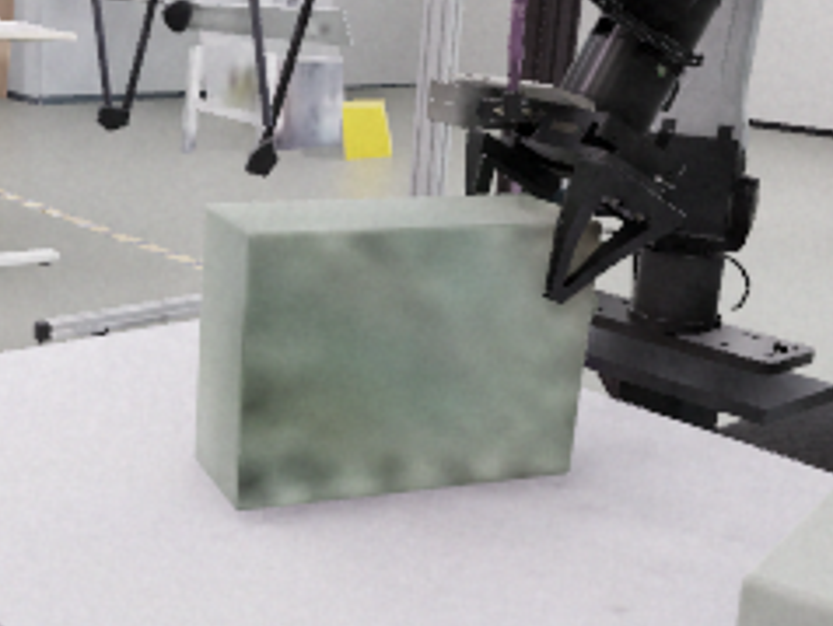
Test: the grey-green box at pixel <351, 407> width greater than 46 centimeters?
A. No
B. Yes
A
